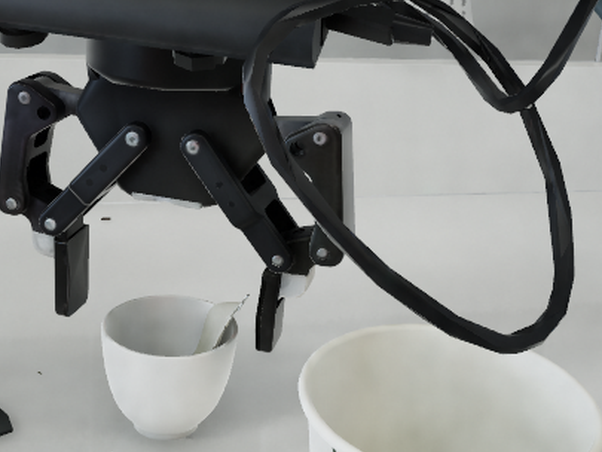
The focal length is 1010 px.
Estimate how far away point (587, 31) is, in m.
0.810
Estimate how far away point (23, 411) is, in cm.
47.1
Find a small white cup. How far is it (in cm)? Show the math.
Position in the image: (146, 391)
Opposite edges: (169, 294), (169, 439)
Size in the image = 439 - 294 = 145 px
Actual size: about 6.8 cm
Depth = focal length * actual size / size in the image = 1010 * 6.8 / 145 = 47.4 cm
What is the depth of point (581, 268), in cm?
68.4
